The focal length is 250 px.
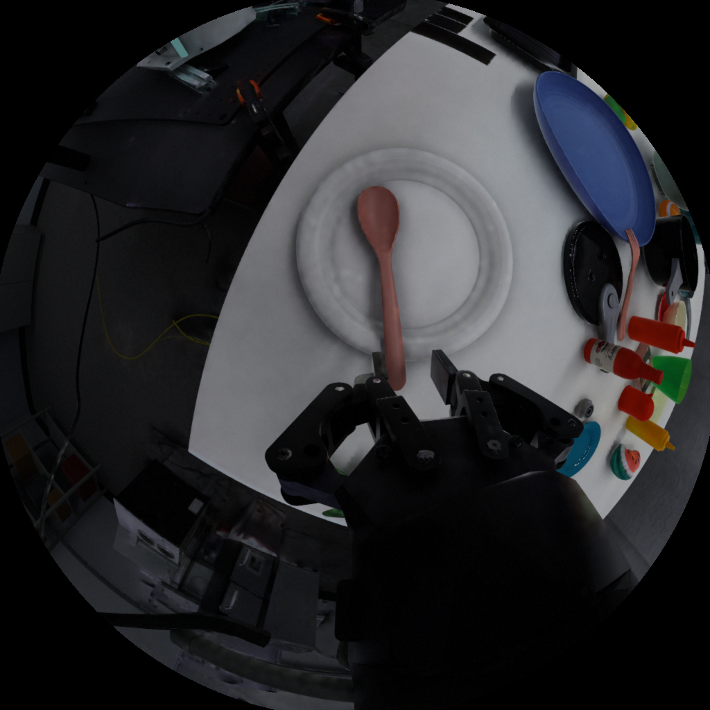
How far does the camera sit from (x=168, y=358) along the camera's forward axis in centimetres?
102.0

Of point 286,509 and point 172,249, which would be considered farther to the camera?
point 286,509

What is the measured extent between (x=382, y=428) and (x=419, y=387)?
0.408 ft

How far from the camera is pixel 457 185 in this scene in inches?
6.39

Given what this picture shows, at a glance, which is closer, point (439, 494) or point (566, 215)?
point (439, 494)

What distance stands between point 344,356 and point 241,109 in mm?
332

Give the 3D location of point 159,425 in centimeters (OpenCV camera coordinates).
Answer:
(-115.6, 41.5, 112.4)

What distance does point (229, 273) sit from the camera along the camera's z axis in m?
0.925

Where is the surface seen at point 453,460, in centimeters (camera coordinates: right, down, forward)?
(3.4, 3.6, 7.6)

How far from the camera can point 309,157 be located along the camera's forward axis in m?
0.169

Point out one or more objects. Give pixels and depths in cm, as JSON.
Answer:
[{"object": "red ketchup bottle", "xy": [636, 325], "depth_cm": 18.1}, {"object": "red domed cylinder", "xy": [629, 395], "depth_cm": 20.6}, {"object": "watermelon slice", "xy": [621, 452], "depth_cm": 22.4}, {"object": "reddish-brown utensil", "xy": [376, 207], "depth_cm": 17.5}, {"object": "black pan", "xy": [581, 260], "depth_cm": 17.1}, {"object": "large blue dish", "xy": [573, 177], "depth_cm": 13.3}]

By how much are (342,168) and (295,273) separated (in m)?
0.094

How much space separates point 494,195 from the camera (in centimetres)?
17.3

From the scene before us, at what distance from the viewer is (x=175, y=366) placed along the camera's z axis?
103.0 centimetres

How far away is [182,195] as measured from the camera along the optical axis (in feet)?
0.679

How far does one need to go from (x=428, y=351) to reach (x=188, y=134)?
39.5 centimetres

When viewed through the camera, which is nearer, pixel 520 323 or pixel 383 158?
pixel 383 158

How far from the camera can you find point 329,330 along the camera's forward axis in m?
0.207
